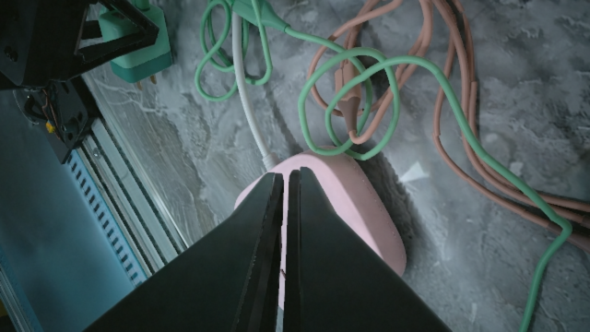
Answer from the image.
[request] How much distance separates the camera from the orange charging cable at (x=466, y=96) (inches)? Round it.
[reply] 8 in
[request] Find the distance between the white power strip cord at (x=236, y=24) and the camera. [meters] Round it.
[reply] 0.27 m
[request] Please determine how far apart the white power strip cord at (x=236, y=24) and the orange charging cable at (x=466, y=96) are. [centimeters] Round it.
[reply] 15 cm
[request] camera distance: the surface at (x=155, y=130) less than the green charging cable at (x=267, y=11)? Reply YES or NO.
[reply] NO
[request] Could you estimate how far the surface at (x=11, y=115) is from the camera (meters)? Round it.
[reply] 0.55 m
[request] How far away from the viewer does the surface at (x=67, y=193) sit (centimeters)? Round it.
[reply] 51 cm
